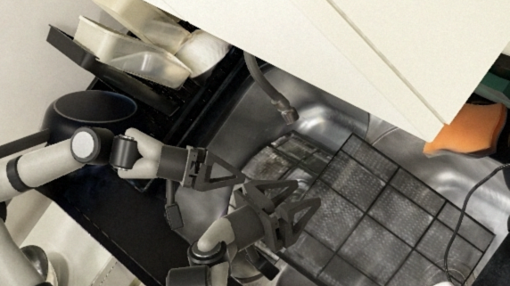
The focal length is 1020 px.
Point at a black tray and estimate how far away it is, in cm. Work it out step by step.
Location: (64, 45)
Opposite edges: (47, 34), (176, 110)
Size in pixels = √((176 - 47)² + (110 - 34)²) = 150 px
Physical size ≈ 29.2 cm
Distance = focal length × physical size / size in pixels = 1020 × 29.2 / 150 = 198.6 cm
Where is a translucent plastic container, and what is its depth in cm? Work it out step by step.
Location: (111, 42)
Opposite edges: (75, 32), (187, 77)
Size in pixels = √((187 - 75)² + (77 - 32)²) = 121 px
Physical size ≈ 22.8 cm
Distance = focal length × physical size / size in pixels = 1020 × 22.8 / 121 = 192.2 cm
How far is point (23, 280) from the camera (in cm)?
180.8
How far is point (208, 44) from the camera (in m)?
1.997
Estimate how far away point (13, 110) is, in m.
2.103
